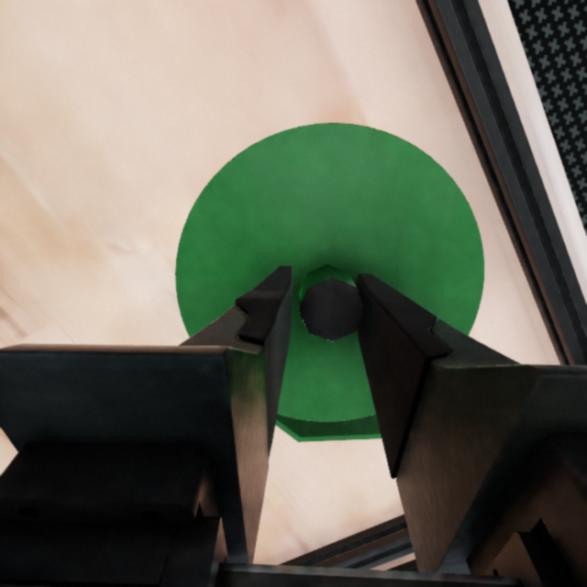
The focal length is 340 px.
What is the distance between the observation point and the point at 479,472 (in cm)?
4.7

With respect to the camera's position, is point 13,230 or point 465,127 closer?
point 465,127

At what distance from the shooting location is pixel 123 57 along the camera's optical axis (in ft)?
0.672

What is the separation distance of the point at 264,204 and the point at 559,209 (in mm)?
222

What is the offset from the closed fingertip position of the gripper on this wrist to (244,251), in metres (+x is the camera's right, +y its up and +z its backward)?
(-0.028, 0.013, -0.002)

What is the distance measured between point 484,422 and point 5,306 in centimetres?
32.0

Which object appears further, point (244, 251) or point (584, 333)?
point (584, 333)

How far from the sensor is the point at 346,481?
0.958 feet

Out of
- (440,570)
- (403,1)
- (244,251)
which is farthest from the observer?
(403,1)

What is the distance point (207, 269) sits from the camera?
0.115 m

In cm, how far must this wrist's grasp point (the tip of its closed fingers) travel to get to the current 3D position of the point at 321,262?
1.0

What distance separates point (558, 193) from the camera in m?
0.221

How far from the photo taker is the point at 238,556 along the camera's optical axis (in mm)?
61

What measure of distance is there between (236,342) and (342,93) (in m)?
0.203

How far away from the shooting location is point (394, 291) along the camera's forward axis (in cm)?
9.0

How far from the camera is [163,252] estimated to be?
0.239m

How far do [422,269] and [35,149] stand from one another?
0.836ft

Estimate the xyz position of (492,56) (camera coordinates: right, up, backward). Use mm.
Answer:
(108, 130, -183)

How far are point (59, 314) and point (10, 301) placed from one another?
3.6cm

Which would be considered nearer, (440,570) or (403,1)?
(440,570)

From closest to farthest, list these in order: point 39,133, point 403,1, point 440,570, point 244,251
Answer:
point 440,570
point 244,251
point 403,1
point 39,133

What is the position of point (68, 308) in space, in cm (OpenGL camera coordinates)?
(-17.0, -1.1, -25.2)

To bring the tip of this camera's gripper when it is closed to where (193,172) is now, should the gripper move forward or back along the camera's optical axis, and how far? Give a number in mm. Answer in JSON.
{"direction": "forward", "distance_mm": 113}

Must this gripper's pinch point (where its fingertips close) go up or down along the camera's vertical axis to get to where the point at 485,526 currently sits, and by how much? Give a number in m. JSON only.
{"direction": "down", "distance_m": 0.037}

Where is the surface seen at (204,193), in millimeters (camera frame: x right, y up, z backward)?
(-29, 32, -108)

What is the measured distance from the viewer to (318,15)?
197 millimetres

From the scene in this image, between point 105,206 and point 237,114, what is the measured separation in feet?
0.358
